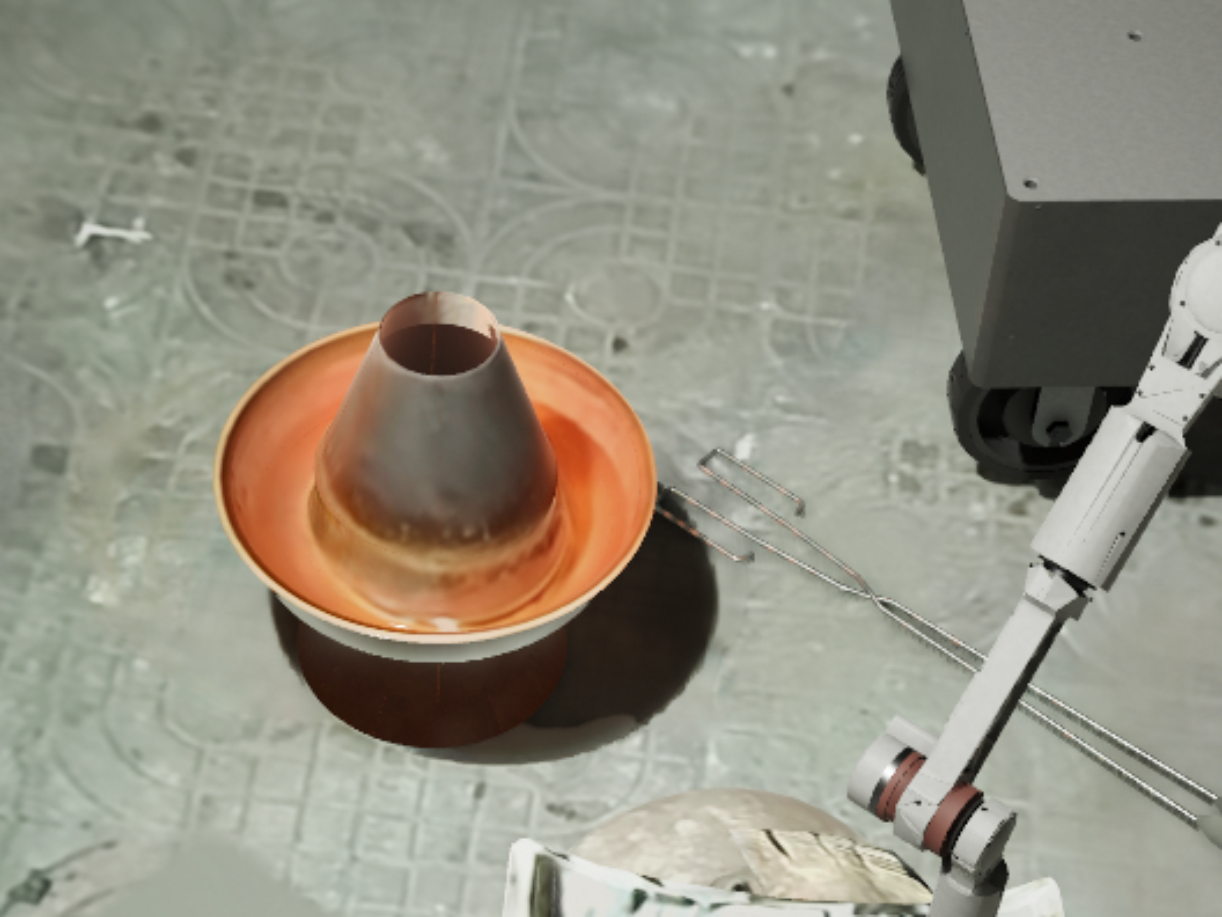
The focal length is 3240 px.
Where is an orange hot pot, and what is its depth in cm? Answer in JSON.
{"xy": [503, 494], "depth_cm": 231.5}
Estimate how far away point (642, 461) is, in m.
2.406
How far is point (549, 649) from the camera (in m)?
2.514
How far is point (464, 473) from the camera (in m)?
2.289
